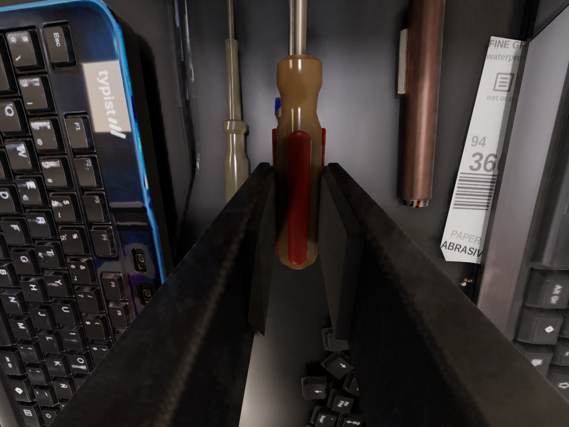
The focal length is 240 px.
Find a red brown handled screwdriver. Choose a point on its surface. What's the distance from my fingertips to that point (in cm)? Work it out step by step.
Where the fingertips would meet: at (298, 200), depth ≈ 9.5 cm
Red brown handled screwdriver: at (298, 148), depth ≈ 7.3 cm
Forward = object depth - fingertip depth = 7.3 - 9.5 = -2.2 cm
Right of the fingertips ≈ -0.1 cm
Down from the fingertips ≈ -1.5 cm
Total distance = sqrt(forward^2 + right^2 + down^2) = sqrt((-2.2)^2 + (-0.1)^2 + (-1.5)^2) = 2.7 cm
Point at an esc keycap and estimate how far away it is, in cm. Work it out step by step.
Pixel: (64, 44)
Edges: (48, 49), (73, 44)
Size in the image = sqrt((73 - 48)^2 + (49 - 44)^2) = 25 px
Actual size ≈ 1.1 cm
Depth = focal length * actual size / size in the image = 240 * 1.1 / 25 = 10.6 cm
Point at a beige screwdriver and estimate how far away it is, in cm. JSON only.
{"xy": [241, 167], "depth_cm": 13.1}
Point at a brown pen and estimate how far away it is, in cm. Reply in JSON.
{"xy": [422, 105], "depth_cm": 11.7}
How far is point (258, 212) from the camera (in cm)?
5.1
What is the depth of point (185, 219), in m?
0.153
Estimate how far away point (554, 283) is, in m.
0.128
